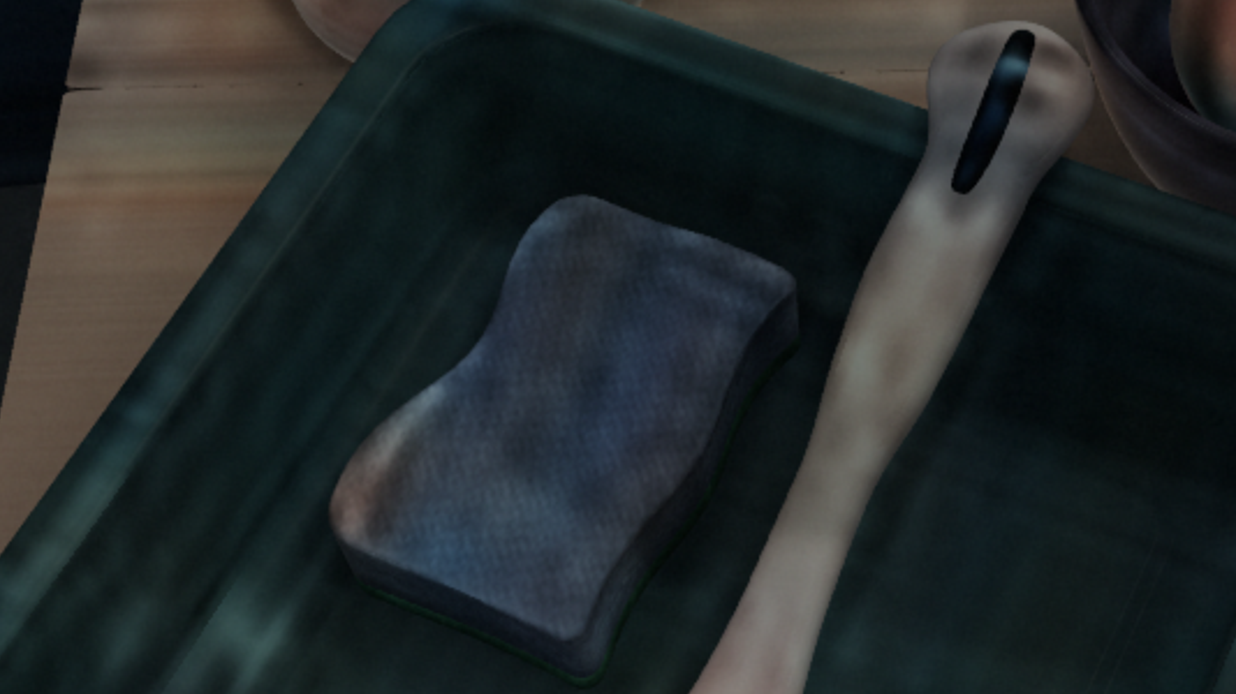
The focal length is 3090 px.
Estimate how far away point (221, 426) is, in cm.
74.7
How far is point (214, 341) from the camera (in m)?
0.739
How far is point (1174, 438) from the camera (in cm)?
79.7
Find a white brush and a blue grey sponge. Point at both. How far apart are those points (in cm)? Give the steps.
White brush: at (887, 362), depth ≈ 72.8 cm
Blue grey sponge: at (570, 463), depth ≈ 75.5 cm
Offset across the image ≈ 8.4 cm
Depth offset = 75.5 − 72.8 = 2.7 cm
Straight-line distance = √(offset across the image² + depth offset²) = √(8.4² + 2.7²) = 8.8 cm
